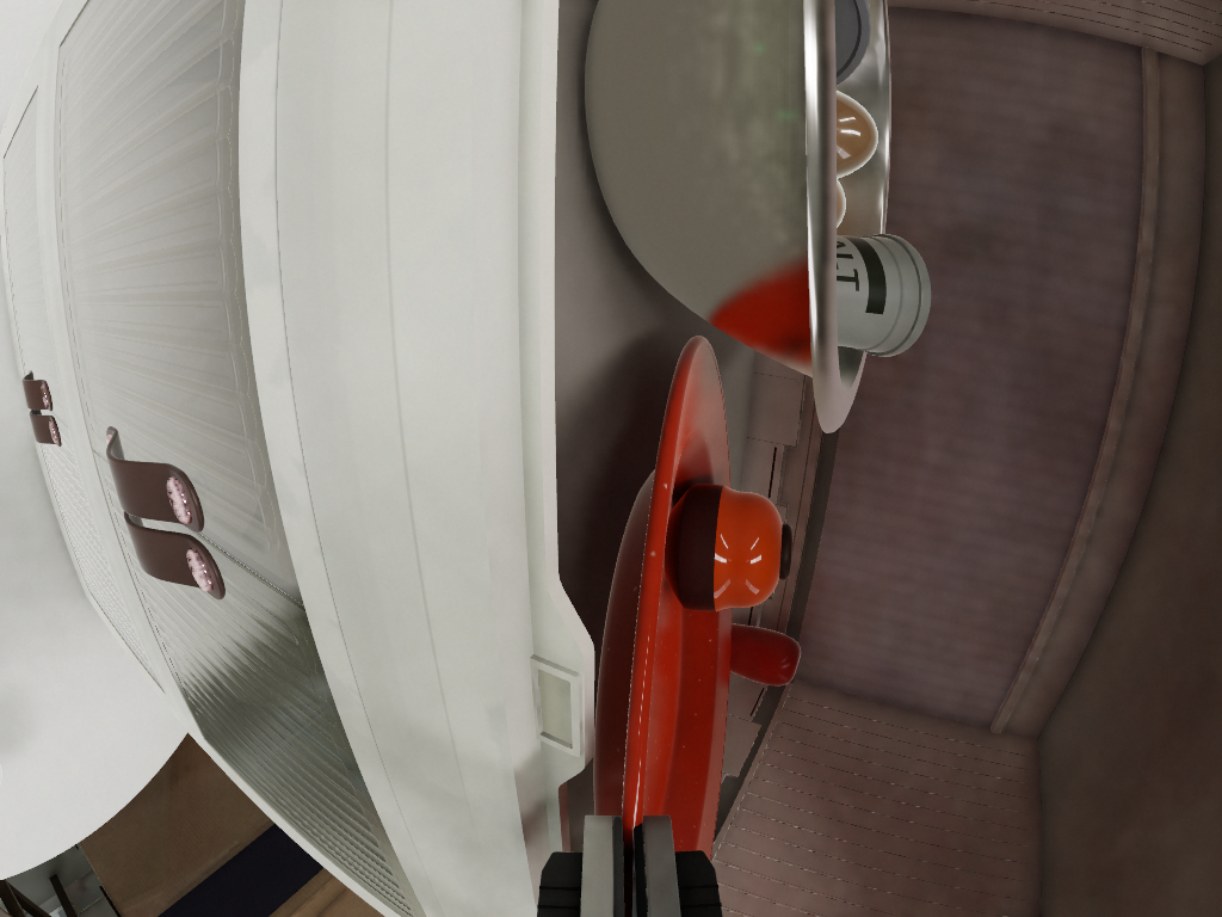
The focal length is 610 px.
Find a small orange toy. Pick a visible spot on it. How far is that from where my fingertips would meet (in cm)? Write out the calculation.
Where the fingertips would meet: pixel (626, 844), depth: about 9.8 cm
Small orange toy: pixel (732, 570), depth: about 22.4 cm
Forward = object depth - fingertip depth = 22.4 - 9.8 = 12.6 cm
Right of the fingertips: about 4.3 cm
Down from the fingertips: about -3.0 cm
Straight-line distance = sqrt(forward^2 + right^2 + down^2) = sqrt(12.6^2 + 4.3^2 + (-3.0)^2) = 13.6 cm
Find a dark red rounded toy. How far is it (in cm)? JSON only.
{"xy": [747, 652], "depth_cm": 37.3}
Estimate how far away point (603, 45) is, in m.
0.12
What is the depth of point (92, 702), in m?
0.44
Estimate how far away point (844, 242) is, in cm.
16.5
